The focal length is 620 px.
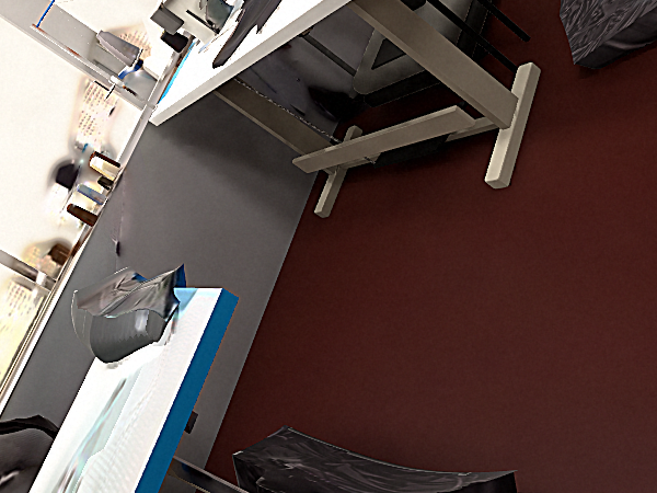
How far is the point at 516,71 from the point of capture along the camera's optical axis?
2.066 m

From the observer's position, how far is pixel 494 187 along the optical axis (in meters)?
1.887

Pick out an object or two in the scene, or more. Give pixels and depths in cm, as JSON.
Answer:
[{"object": "dark cloth", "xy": [256, 3], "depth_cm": 180.6}]

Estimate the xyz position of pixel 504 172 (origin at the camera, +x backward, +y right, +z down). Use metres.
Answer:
(-1.854, 0.459, -0.219)

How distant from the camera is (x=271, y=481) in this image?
4.563ft

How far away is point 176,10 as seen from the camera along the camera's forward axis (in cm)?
198.6

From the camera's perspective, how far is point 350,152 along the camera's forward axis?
87.21 inches

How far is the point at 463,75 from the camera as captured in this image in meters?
1.814

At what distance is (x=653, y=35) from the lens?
1.691 meters

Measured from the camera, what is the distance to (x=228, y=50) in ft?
5.773
